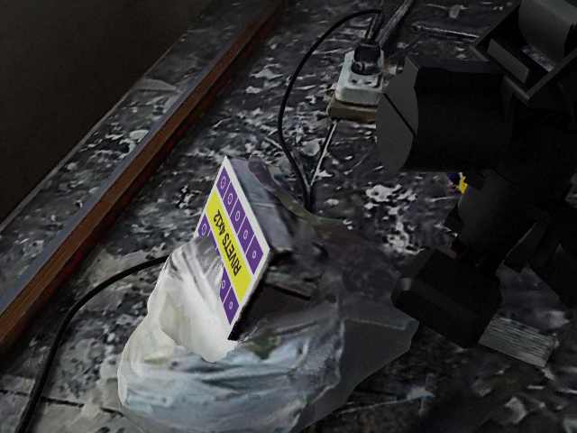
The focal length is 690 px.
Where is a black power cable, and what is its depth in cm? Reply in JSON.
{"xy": [79, 303], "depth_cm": 57.8}
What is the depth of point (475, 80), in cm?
38.5
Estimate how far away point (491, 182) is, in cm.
43.8
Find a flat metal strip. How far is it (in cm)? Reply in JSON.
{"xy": [531, 339], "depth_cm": 52.0}
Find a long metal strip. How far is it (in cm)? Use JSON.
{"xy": [78, 237], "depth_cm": 63.9}
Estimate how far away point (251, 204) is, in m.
0.46
